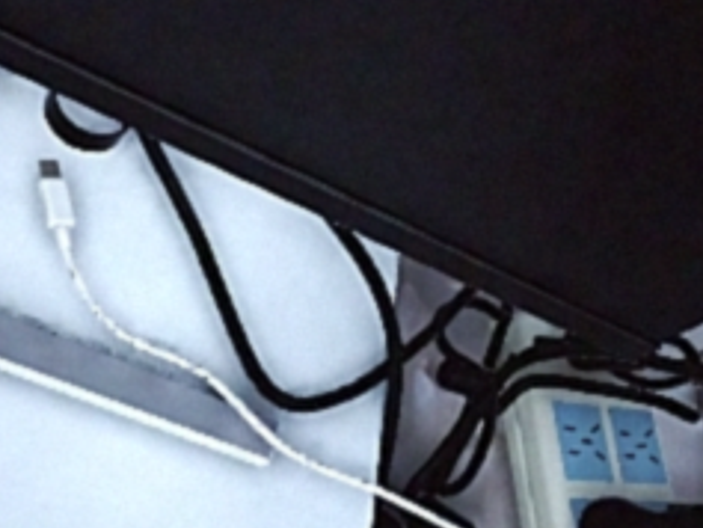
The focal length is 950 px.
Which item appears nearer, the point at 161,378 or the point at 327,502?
the point at 161,378

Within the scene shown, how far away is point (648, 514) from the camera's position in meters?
0.431

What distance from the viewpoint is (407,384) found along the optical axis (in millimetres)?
464

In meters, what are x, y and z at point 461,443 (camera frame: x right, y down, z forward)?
(0.049, 0.081, 0.428)

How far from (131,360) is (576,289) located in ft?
0.506

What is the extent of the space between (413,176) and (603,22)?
0.240 feet

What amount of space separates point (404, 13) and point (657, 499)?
1.138 feet

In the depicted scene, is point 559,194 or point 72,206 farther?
point 72,206

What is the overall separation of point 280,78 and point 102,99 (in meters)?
0.051

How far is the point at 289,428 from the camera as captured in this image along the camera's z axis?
35.6 cm

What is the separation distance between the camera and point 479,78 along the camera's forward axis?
0.778 ft

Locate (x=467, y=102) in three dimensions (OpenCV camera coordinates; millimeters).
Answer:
(29, -41, 244)

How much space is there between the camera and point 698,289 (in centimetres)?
29.8

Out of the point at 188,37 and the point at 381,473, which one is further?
the point at 381,473

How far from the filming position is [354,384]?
373 mm

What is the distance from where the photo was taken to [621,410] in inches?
19.53

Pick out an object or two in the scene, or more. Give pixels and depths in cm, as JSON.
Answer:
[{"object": "white cable", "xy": [51, 185], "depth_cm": 33.5}]

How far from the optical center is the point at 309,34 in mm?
232
